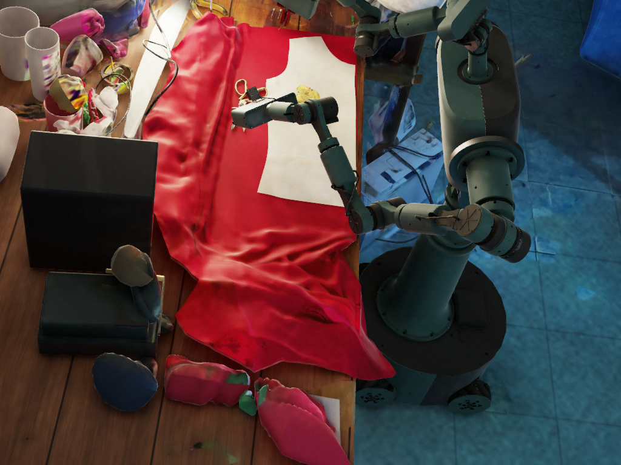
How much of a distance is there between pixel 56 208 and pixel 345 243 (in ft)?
2.317

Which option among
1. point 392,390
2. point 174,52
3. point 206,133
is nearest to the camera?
point 206,133

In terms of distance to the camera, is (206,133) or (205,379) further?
(206,133)

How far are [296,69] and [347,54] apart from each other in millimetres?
178

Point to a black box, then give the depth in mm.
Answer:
(77, 201), 1913 mm

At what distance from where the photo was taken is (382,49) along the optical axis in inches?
119.76

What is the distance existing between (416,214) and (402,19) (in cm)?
74.3

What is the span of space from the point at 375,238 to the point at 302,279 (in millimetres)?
1211

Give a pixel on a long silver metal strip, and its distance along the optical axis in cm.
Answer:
[147, 74], 247.2 cm

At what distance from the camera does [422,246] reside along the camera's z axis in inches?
102.15

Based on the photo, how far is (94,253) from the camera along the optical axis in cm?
207.0

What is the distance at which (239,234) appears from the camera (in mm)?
2263

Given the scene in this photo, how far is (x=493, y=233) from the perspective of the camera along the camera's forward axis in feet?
6.191

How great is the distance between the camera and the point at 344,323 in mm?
2128

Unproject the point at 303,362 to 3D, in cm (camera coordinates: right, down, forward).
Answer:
(-1.5, 28.7, 203.5)

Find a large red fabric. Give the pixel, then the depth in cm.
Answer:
[200, 162], 234.6 cm

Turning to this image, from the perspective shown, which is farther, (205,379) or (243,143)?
(243,143)

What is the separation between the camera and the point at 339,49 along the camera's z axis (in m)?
2.708

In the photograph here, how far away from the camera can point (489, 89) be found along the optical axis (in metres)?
2.042

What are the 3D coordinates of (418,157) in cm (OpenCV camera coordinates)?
(38.0, -26.6, 325.8)
